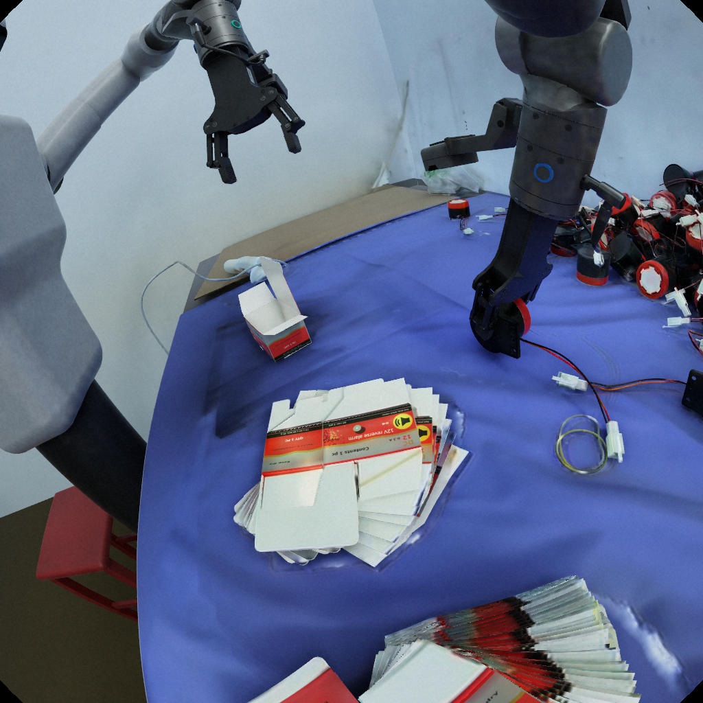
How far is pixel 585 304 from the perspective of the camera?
357mm

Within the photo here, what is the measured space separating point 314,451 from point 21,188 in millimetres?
425

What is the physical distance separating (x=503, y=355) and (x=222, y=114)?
0.392 meters

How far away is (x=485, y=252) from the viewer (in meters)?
0.538

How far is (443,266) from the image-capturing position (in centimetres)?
52.9

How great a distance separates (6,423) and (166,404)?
0.228m

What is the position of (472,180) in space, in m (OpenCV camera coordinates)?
(0.364, -0.513, 0.862)

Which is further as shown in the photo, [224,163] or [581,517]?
[224,163]

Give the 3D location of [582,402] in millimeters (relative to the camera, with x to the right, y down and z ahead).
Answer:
(209, 46, 248)

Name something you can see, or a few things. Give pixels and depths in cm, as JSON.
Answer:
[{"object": "flat box", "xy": [385, 445], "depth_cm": 25.6}]

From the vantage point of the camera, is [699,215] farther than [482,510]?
Yes

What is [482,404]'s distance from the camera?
0.283 m

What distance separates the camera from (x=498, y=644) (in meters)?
0.104

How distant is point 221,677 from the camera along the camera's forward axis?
0.134m

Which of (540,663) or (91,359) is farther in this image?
(91,359)

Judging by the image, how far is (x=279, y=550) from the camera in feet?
0.665

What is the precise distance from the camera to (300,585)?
19.0 centimetres

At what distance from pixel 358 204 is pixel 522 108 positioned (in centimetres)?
96.5
